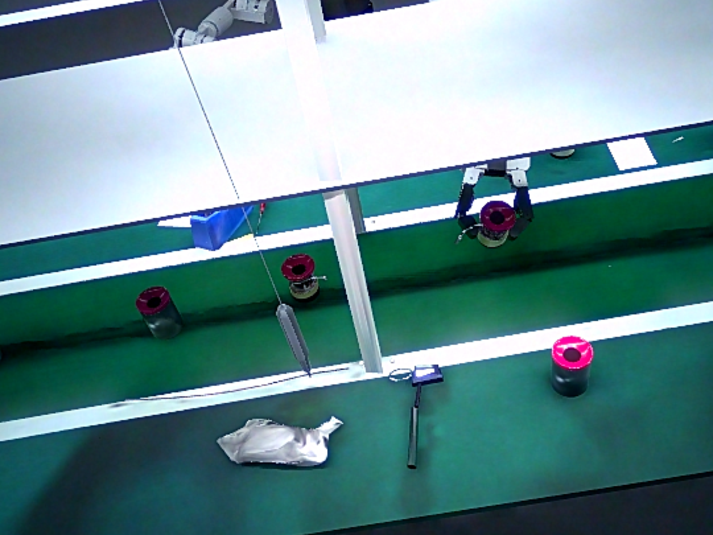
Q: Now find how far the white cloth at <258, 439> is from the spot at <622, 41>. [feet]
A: 3.3 feet
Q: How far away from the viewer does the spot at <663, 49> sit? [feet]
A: 4.1 feet
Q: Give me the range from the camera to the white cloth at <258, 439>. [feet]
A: 4.8 feet
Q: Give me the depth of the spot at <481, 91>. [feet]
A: 4.1 feet
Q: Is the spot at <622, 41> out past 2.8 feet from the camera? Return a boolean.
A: true
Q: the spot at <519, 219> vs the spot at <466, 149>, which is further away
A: the spot at <519, 219>
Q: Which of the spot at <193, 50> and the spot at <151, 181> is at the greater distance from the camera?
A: the spot at <193, 50>
